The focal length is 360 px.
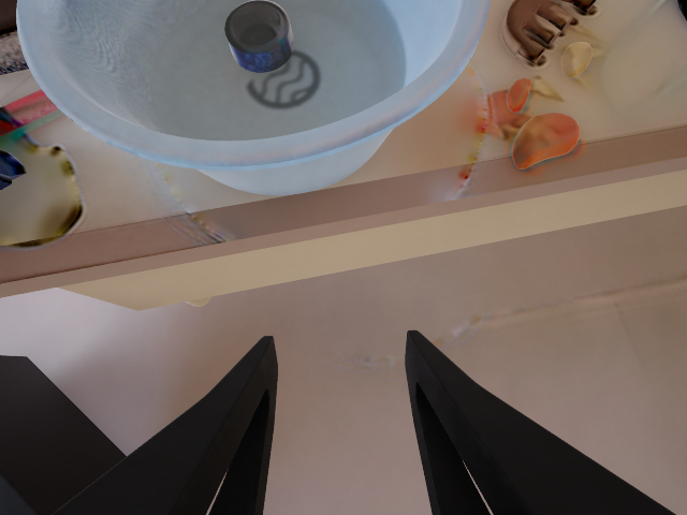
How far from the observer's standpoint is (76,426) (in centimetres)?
59.6

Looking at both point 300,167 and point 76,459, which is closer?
point 300,167

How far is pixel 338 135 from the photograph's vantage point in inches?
7.13

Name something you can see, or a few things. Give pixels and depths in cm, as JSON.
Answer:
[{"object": "orange-red oval food", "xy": [544, 144], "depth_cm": 29.2}]

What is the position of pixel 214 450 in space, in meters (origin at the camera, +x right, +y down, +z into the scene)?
(-0.021, 0.032, 0.059)

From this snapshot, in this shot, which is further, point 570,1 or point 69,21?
point 570,1

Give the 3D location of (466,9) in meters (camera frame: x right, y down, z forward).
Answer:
(0.070, -0.141, 0.204)

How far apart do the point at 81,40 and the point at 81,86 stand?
63 millimetres

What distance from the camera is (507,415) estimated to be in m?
0.063

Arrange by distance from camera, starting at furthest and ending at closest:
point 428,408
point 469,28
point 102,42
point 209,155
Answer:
point 102,42 → point 469,28 → point 209,155 → point 428,408

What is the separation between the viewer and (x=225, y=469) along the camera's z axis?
0.064m

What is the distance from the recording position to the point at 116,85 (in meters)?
0.253

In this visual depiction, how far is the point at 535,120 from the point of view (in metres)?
0.302

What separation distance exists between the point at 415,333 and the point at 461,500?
4.0 cm

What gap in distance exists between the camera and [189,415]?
66 mm

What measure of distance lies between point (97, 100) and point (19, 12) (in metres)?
0.074

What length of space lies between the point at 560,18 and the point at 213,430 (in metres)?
0.442

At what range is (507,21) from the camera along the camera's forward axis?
13.29 inches
